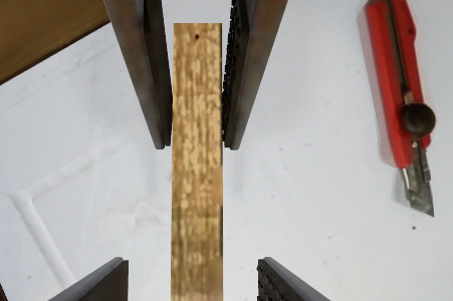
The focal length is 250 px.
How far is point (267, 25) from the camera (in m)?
0.060
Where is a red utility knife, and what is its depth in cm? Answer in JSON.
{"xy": [393, 51], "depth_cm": 18.9}
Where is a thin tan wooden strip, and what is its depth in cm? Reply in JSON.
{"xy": [204, 176], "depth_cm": 10.8}
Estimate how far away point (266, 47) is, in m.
0.065
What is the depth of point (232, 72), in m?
0.076
